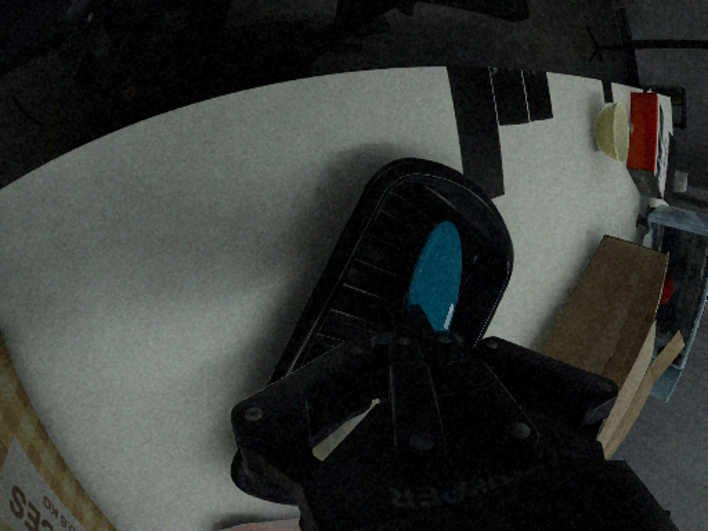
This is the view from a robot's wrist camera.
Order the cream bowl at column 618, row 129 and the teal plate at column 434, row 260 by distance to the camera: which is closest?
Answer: the teal plate
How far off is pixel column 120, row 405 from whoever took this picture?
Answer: approximately 147 millimeters
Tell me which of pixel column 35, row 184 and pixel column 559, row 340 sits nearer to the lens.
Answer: pixel column 35, row 184
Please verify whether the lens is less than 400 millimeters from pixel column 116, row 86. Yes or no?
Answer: yes
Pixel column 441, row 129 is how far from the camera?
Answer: approximately 207 millimeters
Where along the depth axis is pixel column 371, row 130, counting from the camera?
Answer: approximately 182 millimeters
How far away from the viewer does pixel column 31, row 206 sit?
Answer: approximately 102 millimeters
